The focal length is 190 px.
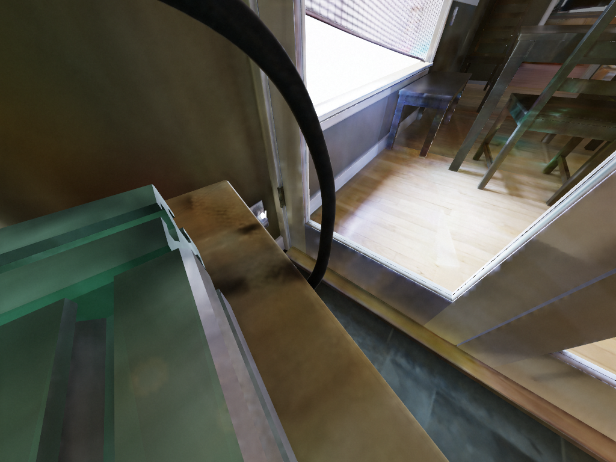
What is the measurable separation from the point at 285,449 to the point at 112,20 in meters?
0.551

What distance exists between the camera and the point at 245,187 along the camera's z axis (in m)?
0.664

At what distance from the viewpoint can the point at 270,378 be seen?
0.198 feet

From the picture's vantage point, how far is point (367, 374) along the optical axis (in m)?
0.061

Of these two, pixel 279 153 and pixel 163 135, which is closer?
pixel 163 135

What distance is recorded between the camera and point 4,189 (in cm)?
29.3

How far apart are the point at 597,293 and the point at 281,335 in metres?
0.597

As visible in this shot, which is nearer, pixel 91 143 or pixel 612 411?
pixel 91 143

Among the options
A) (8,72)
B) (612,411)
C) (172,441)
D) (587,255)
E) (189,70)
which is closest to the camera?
(172,441)

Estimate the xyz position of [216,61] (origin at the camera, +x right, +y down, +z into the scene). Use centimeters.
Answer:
(-20.8, -38.4, 43.9)

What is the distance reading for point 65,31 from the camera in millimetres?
277

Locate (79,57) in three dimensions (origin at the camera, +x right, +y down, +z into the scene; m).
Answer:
(-0.349, -0.265, 0.295)

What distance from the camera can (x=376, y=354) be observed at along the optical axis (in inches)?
27.40

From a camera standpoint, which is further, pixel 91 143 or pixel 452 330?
pixel 452 330

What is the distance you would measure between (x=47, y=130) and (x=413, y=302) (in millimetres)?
943

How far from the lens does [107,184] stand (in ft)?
1.255

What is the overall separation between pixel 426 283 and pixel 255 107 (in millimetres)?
736

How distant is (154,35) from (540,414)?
1.316m

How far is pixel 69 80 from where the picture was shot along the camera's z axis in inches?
11.69

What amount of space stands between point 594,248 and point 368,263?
0.463 m

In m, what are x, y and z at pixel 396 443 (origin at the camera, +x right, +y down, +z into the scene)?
(0.023, 0.055, 0.050)

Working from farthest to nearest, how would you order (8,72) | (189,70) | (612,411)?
(612,411)
(189,70)
(8,72)

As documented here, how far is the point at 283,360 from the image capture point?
63 mm
